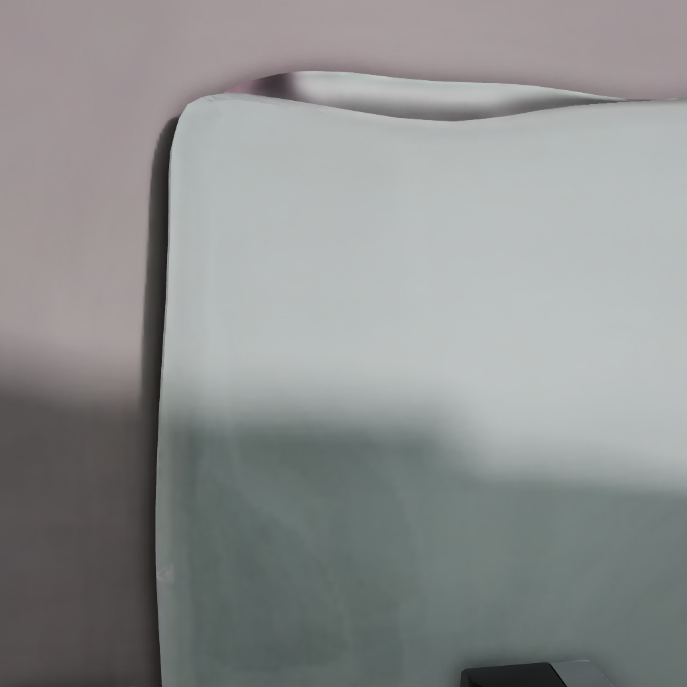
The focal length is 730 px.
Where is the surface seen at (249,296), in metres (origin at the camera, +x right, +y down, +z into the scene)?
(-0.013, -0.006, 0.097)

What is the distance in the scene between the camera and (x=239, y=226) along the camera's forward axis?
0.319ft

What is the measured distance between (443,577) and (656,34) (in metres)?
0.106

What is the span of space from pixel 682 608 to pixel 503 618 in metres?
0.031

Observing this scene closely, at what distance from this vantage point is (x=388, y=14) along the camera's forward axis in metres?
0.121

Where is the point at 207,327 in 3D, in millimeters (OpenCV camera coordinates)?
(-18, -2, 96)

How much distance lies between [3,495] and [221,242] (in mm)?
51

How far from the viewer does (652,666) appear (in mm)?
111

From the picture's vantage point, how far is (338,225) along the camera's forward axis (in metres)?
0.099

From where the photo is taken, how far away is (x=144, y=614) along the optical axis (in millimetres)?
113

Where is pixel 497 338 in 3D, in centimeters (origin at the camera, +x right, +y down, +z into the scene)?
(2.1, -0.1, 10.3)

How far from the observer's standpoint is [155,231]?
0.112m

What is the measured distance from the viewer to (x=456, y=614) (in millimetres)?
100

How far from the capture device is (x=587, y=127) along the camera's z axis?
0.109 meters

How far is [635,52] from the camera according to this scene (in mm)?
135

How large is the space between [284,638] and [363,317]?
4.4 cm

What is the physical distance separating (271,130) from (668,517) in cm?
8.1

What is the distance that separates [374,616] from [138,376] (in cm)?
4.9
